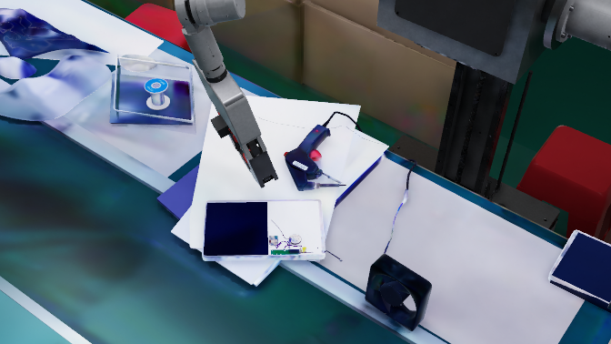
measured depth of the dark blue soldering gun located at (303, 161) (feet) ... 5.8
the rectangular electronic panel located at (253, 224) depth from viewpoint (feet) ... 5.4
the cardboard box located at (341, 45) distance to camera (feet) ... 9.7
nearer of pixel (571, 151) and the white sheet located at (366, 149) ... white sheet located at (366, 149)
